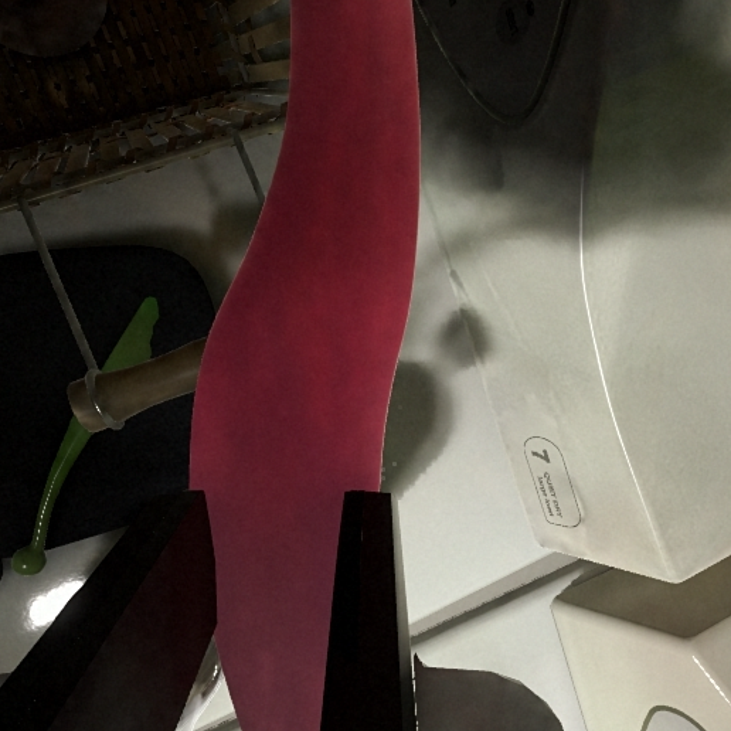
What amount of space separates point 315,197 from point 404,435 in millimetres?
263

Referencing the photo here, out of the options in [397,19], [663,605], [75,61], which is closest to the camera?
[397,19]

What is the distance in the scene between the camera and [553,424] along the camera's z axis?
0.294 meters

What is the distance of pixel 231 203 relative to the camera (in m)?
0.289

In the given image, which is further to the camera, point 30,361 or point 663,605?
point 663,605

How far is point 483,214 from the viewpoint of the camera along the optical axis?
0.919 feet

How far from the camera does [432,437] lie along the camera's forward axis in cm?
32.3

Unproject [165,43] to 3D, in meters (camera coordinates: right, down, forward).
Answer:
(-0.102, -0.164, 0.271)

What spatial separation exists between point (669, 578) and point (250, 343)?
0.296m

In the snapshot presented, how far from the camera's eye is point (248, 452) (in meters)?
0.070

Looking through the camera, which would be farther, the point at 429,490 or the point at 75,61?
the point at 429,490

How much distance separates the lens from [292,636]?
0.231 ft

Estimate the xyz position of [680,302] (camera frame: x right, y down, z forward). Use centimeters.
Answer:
(16.5, -3.3, 26.5)

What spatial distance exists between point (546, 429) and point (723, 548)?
0.374 feet

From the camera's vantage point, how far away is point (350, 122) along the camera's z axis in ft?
0.215

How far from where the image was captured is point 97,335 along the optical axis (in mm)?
267

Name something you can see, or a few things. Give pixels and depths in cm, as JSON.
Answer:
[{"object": "green utensil", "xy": [23, 557], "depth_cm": 26.5}, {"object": "basket", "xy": [87, 400], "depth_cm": 17.2}]

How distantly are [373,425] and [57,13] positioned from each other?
10.48 inches
